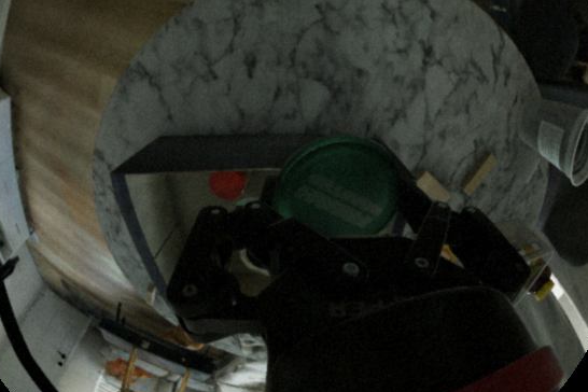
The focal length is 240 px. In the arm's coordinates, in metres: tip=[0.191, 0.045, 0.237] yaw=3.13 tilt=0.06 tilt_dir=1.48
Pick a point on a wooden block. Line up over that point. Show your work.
Wooden block: pixel (474, 179)
Spot straight below the gripper: (319, 126)
Error right in the image: about 0.259 m
Error up in the image: about -0.062 m
Image right, in the arm's axes = (cos(yaw), sin(yaw)) = (cos(3.13), sin(3.13)) = (-1.000, 0.012)
Image up, in the arm's axes = (-sin(yaw), cos(yaw)) = (-0.012, -1.000)
Move = error right * image right + error up * image up = 0.259 * (-1.000, 0.012) + (-0.062) * (-0.012, -1.000) = (-0.258, 0.065) m
Goal = tip + move = (0.191, 0.045) + (-0.258, 0.065) = (-0.067, 0.110) m
Distance to move = sqrt((-0.258)^2 + 0.065^2) = 0.266 m
Already lined up (within 0.02 m)? 0.266 >= 0.02, so no
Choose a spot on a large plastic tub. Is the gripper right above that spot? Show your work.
Large plastic tub: pixel (539, 130)
Spot straight below the gripper: (319, 126)
Error right in the image: about 0.342 m
Error up in the image: about 0.043 m
Image right, in the arm's axes = (cos(yaw), sin(yaw)) = (cos(3.13), sin(3.13)) = (-1.000, 0.012)
Image up, in the arm's axes = (-sin(yaw), cos(yaw)) = (-0.012, -1.000)
Move = error right * image right + error up * image up = 0.342 * (-1.000, 0.012) + 0.043 * (-0.012, -1.000) = (-0.343, -0.039) m
Goal = tip + move = (0.191, 0.045) + (-0.343, -0.039) = (-0.152, 0.006) m
Distance to move = sqrt((-0.343)^2 + (-0.039)^2) = 0.345 m
Lined up (within 0.02 m)? 0.345 >= 0.02, so no
